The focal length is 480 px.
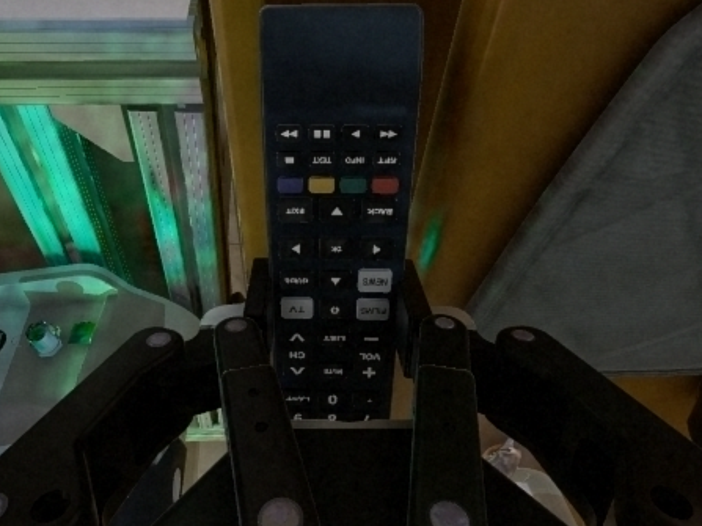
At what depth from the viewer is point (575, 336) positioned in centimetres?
23.7

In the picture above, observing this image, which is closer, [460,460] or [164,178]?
[460,460]

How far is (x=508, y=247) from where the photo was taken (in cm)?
18.7

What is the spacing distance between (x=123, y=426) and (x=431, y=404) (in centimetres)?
6.5

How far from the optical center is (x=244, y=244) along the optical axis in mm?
256

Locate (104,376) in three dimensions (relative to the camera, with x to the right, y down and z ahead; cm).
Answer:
(-5.5, 2.5, 10.4)

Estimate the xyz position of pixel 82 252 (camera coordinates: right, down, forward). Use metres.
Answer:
(-0.173, -0.007, 0.296)

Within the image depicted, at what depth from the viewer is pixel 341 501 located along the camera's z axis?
85 millimetres

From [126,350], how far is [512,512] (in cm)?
8.7

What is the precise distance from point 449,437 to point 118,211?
299mm

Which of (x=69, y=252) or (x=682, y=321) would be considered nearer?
(x=682, y=321)

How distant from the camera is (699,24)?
0.395 feet

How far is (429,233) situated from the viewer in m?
0.183

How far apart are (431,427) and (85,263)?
28.6 centimetres

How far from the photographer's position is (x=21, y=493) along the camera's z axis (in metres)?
0.078

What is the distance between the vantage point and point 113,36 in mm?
194

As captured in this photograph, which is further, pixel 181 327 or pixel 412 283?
pixel 181 327
